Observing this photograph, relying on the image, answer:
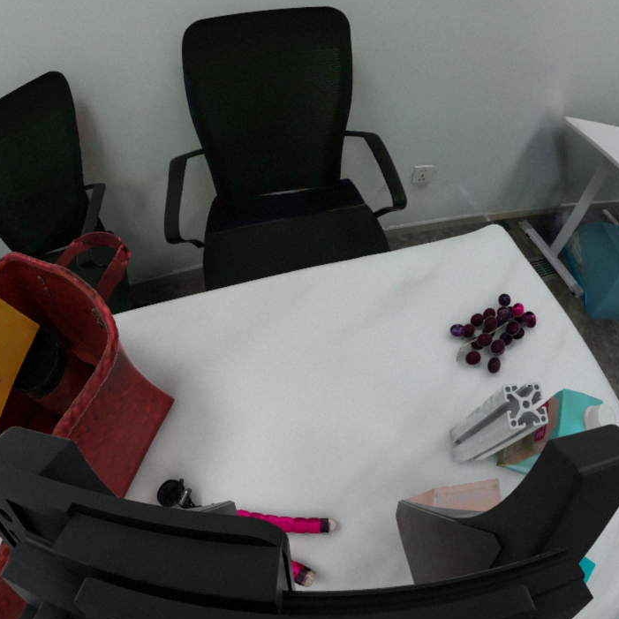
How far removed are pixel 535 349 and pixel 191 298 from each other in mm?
489

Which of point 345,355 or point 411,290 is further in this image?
point 411,290

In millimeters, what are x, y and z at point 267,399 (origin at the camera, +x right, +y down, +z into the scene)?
(-48, 103, 385)

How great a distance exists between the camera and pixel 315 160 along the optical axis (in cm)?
95.0

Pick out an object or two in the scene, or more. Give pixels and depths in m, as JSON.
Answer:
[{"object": "silver aluminium profile", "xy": [517, 416], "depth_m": 0.230}, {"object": "dark red grapes", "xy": [494, 348], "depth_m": 0.377}]

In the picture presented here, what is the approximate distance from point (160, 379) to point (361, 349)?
0.832 ft

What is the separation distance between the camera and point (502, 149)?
49.09 inches

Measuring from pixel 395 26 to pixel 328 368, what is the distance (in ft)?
3.319

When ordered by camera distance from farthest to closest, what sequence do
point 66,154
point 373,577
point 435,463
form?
point 66,154 > point 435,463 > point 373,577

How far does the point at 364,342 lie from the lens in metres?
0.424

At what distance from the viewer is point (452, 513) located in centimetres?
8.8

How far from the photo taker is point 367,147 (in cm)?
113.6

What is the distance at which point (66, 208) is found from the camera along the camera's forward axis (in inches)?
32.12

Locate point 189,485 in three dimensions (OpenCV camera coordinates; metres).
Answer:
(-0.131, 0.190, 0.327)

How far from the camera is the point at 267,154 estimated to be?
89.6cm

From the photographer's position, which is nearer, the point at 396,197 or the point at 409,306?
the point at 409,306

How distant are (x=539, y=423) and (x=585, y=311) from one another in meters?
1.554

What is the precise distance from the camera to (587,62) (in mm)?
871
